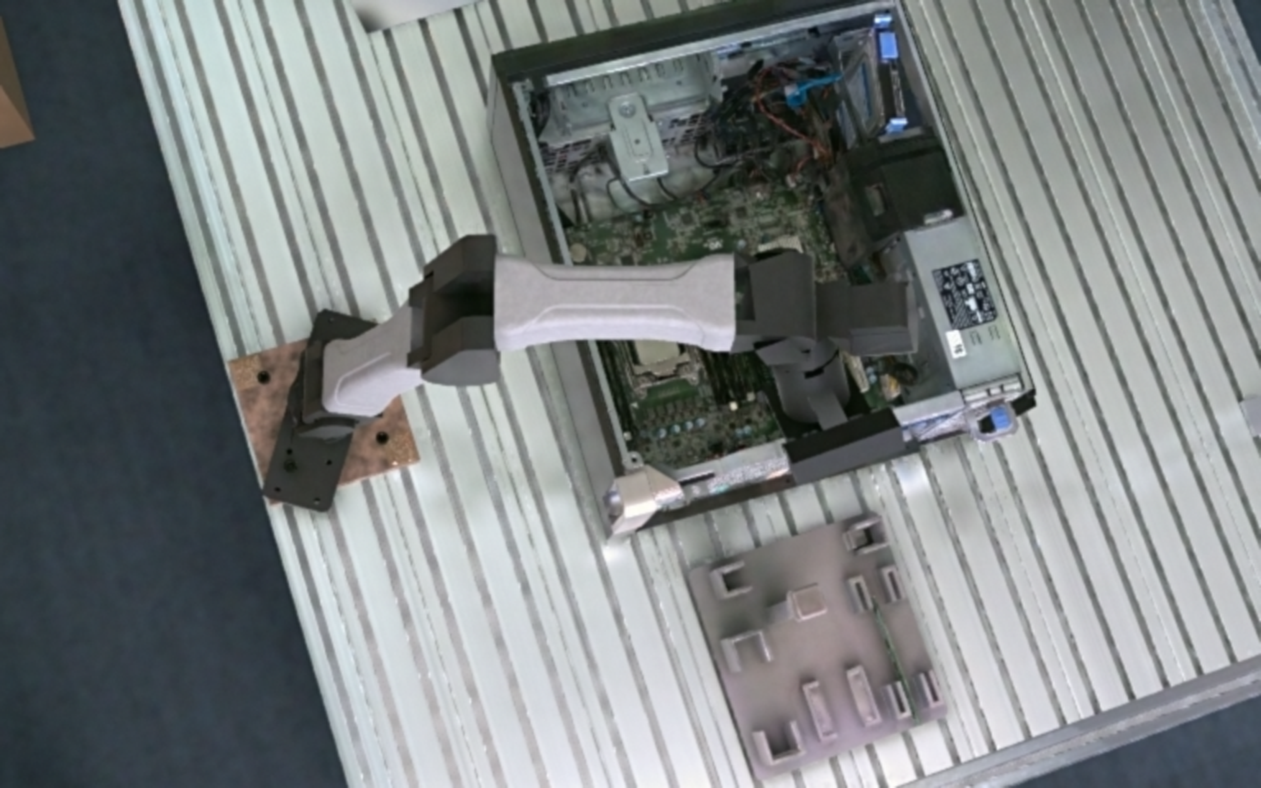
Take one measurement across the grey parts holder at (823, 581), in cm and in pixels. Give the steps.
Real size ≈ 21.8 cm
Opposite edges: (782, 540), (853, 748)
Size in the image = √((853 - 782)² + (748 - 540)²) = 220 px
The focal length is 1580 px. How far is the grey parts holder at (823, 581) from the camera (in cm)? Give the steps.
Depth = focal length · real size / size in the image = 1580 · 21.8 / 220 = 156.6 cm
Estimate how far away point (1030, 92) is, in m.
1.768
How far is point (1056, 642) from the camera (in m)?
1.637
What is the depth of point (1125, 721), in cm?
164.0
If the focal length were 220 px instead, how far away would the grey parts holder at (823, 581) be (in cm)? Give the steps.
Depth = focal length · real size / size in the image = 220 · 21.8 / 220 = 21.8 cm
